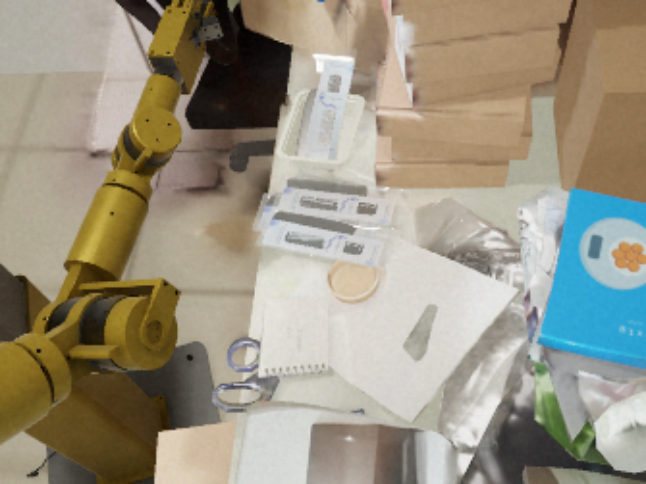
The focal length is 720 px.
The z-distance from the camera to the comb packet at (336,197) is 1172 millimeters.
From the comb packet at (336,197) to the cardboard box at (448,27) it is 362 millimeters.
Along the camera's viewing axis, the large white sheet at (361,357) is 1022 millimeters out.
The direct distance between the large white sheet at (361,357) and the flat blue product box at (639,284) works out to 383 millimeters.
